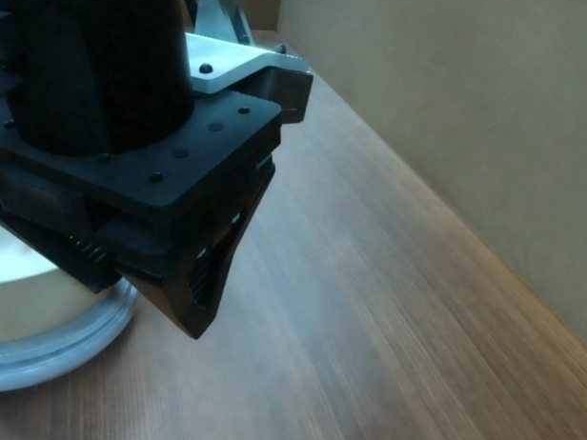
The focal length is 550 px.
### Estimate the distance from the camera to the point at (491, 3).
The point at (491, 3) sits about 51.9 cm away.

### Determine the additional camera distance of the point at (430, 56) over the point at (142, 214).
by 46.9 cm

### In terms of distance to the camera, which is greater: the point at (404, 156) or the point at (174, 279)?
The point at (404, 156) is deeper.

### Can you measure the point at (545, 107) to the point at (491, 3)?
About 12.9 cm, straight-line.

